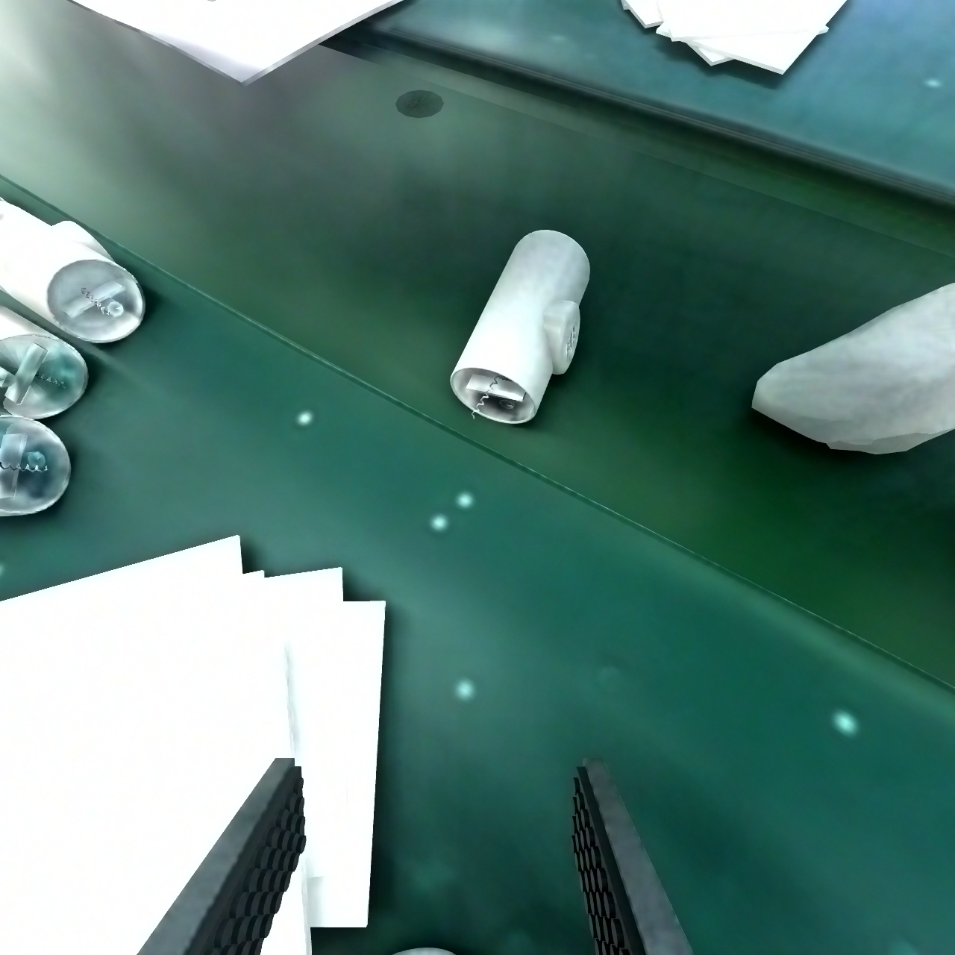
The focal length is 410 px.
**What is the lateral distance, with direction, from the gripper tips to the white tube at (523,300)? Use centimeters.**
3.1 cm right

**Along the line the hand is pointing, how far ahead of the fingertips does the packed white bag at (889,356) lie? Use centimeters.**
6.4 cm

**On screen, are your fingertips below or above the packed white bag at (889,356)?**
Below

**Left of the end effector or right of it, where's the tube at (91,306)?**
Left

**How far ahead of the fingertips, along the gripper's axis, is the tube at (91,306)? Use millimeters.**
136 mm

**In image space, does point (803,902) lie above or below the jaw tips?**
Below

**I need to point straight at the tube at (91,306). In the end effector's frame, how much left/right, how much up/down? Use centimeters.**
19.6 cm left and 15.3 cm up

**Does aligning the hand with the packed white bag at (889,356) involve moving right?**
Yep

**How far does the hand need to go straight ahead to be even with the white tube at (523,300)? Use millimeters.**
110 mm

